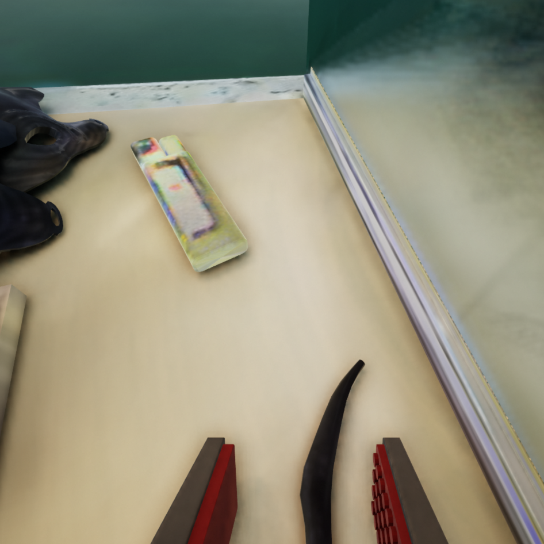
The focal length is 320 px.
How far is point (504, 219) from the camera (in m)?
0.088
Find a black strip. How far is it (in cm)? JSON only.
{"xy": [317, 471], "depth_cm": 10.0}
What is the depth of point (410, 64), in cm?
11.5
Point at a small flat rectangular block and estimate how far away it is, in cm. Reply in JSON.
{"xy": [168, 165], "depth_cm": 16.7}
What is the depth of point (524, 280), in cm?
8.5
